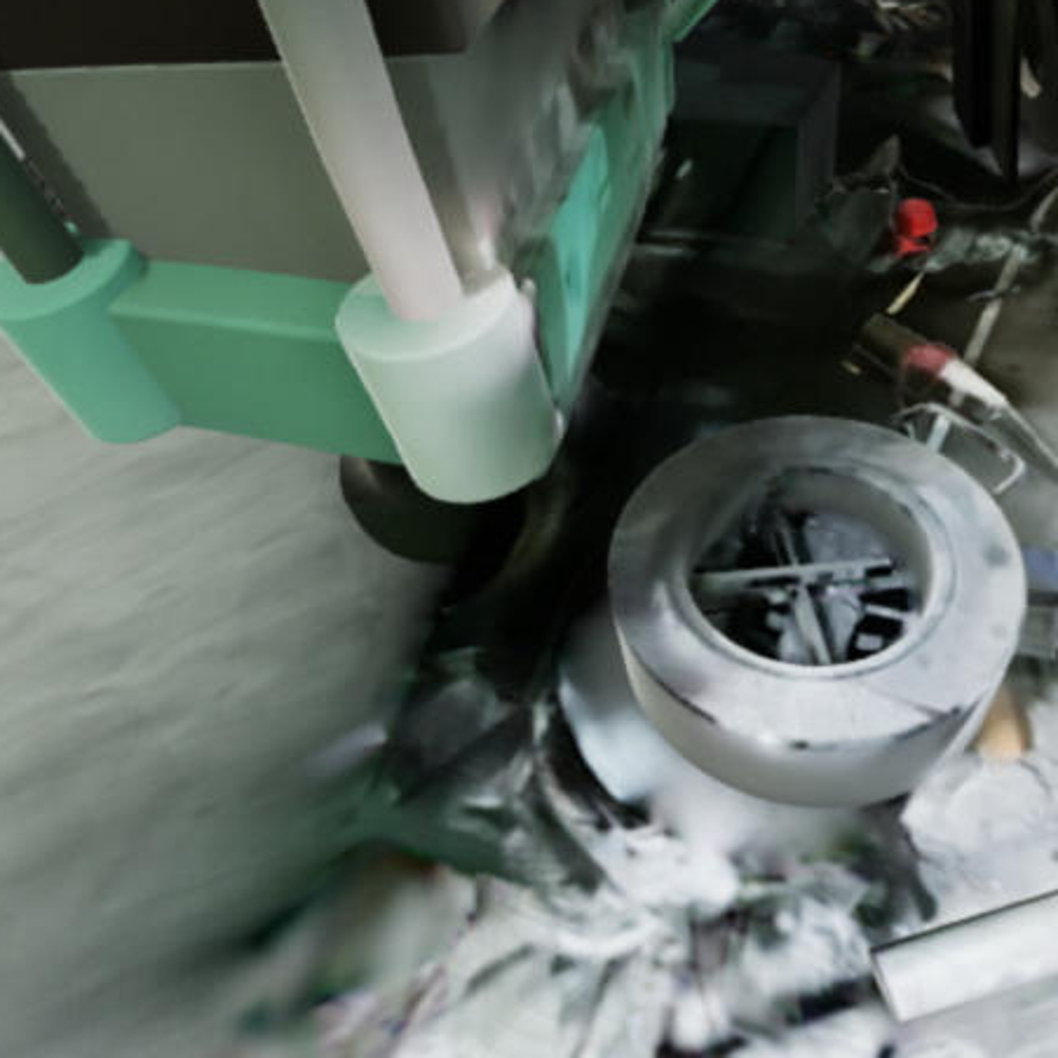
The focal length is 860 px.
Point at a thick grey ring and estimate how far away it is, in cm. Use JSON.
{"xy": [833, 632], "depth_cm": 90.3}
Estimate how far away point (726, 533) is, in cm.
100.9
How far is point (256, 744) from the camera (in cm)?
103.6
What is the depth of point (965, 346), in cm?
121.7
